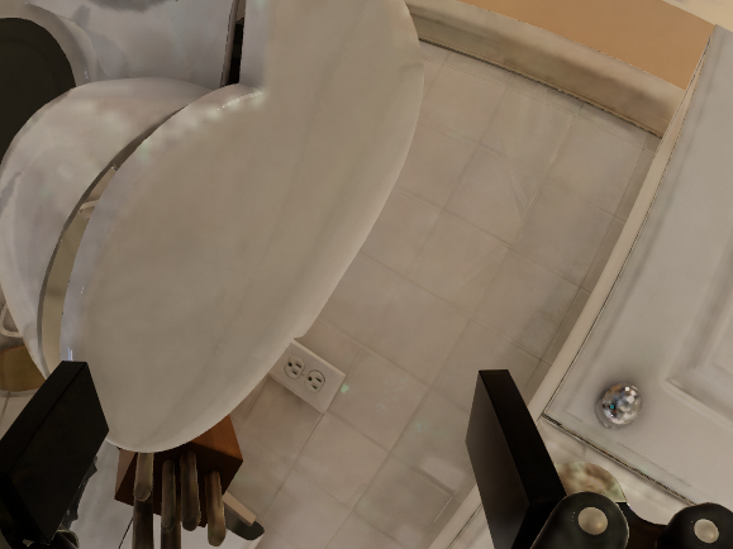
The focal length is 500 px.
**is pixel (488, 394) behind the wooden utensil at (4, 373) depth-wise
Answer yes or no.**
No.

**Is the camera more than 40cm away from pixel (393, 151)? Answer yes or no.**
No.

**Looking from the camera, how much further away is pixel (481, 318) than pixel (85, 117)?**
51.6cm.

